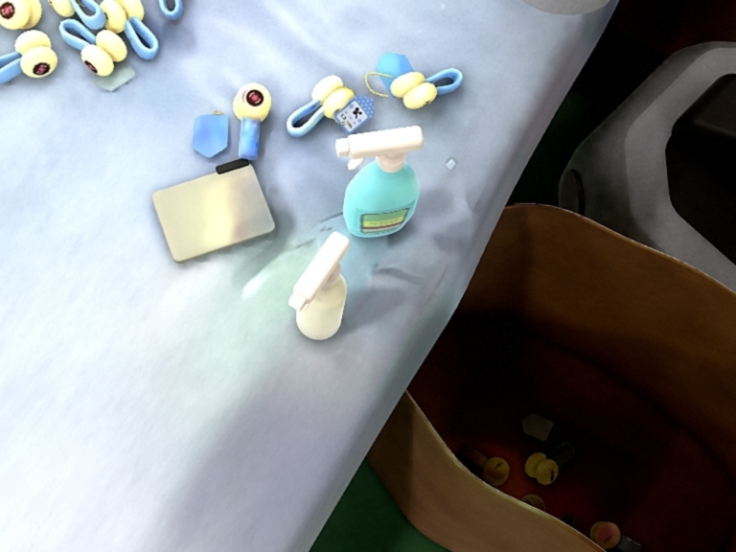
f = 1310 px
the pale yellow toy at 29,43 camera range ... 1.6 metres.
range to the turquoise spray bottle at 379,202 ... 1.4 metres.
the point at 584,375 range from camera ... 2.2 metres.
